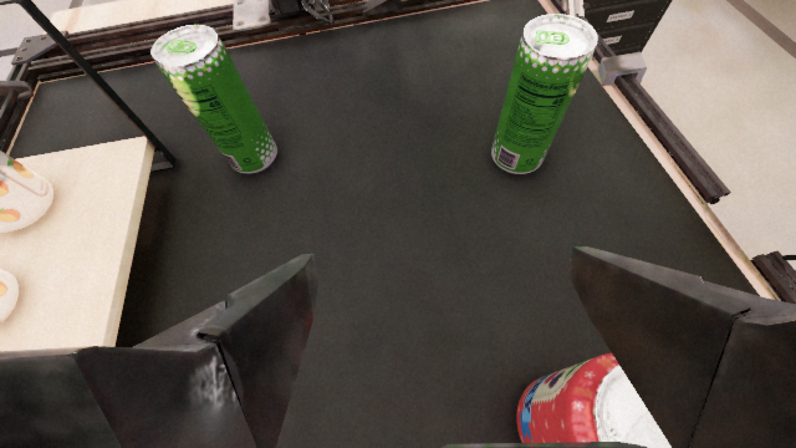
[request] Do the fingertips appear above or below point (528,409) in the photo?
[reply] above
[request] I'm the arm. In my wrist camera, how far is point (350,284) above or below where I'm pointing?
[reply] 12 cm down
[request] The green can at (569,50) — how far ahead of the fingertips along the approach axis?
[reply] 18 cm
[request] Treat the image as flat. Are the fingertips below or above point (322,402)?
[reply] above
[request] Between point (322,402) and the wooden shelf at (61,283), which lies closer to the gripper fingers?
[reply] point (322,402)
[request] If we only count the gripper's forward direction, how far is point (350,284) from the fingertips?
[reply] 17 cm
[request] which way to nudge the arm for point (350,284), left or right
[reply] left
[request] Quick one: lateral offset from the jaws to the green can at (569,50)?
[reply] 11 cm to the right
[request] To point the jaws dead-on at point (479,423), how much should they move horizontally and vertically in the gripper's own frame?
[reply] 4 cm to the right and 18 cm down
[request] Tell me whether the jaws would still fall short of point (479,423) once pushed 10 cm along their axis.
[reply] no
